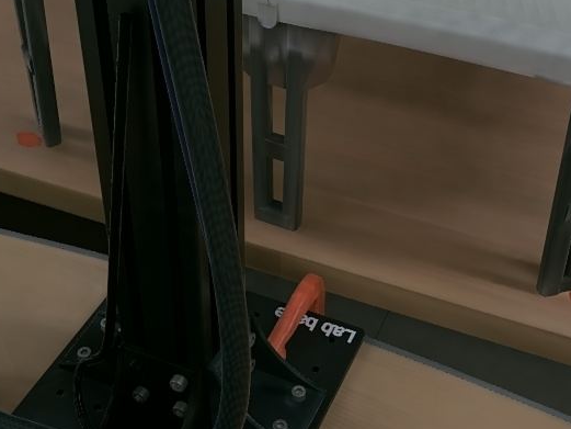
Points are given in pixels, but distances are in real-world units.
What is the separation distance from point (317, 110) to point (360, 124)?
0.154 feet

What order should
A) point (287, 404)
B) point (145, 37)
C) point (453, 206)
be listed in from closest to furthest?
point (145, 37) → point (287, 404) → point (453, 206)

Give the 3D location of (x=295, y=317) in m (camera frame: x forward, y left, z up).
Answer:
(0.689, -0.007, -0.074)

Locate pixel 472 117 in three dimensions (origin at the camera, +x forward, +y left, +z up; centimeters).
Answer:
(93.4, -18.3, 9.4)

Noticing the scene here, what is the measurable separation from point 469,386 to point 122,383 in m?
0.24

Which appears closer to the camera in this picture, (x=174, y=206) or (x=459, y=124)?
(x=174, y=206)

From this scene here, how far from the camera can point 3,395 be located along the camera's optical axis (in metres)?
0.66

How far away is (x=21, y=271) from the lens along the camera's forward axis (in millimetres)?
753

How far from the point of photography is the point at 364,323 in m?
1.73

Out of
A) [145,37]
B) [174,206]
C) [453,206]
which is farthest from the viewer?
[453,206]

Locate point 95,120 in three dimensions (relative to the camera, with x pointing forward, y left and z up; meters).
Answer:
(0.499, 0.098, 0.049)

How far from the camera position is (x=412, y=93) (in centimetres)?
96.5

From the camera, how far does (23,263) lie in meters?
0.76

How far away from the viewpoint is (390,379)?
0.68 meters

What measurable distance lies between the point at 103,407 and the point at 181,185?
0.707 ft

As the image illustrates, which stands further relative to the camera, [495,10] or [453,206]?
[453,206]

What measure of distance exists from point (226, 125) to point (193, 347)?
14.8 cm

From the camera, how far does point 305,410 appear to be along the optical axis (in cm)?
64.0

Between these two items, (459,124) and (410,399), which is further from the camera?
(459,124)

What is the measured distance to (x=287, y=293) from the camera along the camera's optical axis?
5.869 ft

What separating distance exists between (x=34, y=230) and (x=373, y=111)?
0.39 metres

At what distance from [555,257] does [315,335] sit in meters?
0.19

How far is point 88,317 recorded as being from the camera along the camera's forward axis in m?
0.72
